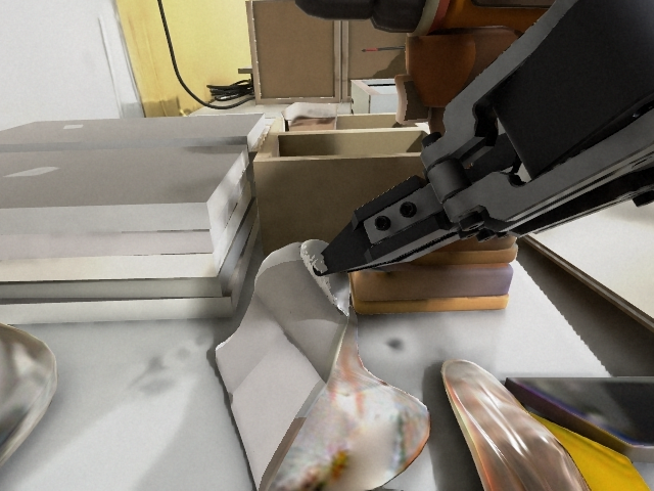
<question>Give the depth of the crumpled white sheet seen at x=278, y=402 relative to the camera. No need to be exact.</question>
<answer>Depth: 0.17 m.</answer>
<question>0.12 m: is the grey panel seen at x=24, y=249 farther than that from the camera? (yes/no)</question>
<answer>Yes.</answer>
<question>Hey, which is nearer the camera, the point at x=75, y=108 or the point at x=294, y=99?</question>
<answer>The point at x=75, y=108 is in front.</answer>
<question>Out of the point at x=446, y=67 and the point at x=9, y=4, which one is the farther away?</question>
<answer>The point at x=9, y=4 is further.</answer>
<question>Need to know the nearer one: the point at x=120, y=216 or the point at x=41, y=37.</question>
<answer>The closer one is the point at x=120, y=216.</answer>
